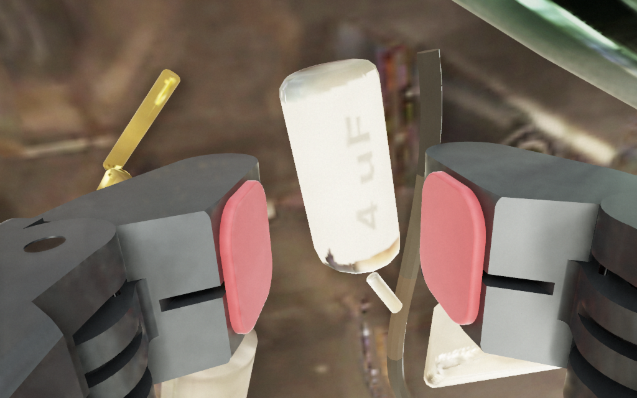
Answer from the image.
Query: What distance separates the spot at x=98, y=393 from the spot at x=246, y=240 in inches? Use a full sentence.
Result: The estimated distance from the spot at x=246, y=240 to the spot at x=98, y=393 is 1.6 inches.
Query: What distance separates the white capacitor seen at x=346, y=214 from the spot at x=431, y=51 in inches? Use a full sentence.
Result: The estimated distance from the spot at x=431, y=51 to the white capacitor seen at x=346, y=214 is 2.1 inches.
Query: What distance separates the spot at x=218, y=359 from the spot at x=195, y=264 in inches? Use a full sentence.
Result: The estimated distance from the spot at x=195, y=264 to the spot at x=218, y=359 is 1.0 inches.
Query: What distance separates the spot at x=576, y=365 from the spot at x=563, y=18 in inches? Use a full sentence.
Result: The estimated distance from the spot at x=563, y=18 to the spot at x=576, y=365 is 2.7 inches.
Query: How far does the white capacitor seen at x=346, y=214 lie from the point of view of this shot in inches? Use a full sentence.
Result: The estimated depth of the white capacitor seen at x=346, y=214 from the camera is 4.6 inches.
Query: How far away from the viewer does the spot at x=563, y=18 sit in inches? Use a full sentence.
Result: The range from the camera to the spot at x=563, y=18 is 3.3 inches.
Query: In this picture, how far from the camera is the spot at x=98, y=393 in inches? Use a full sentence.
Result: By my estimate, the spot at x=98, y=393 is 2.7 inches from the camera.
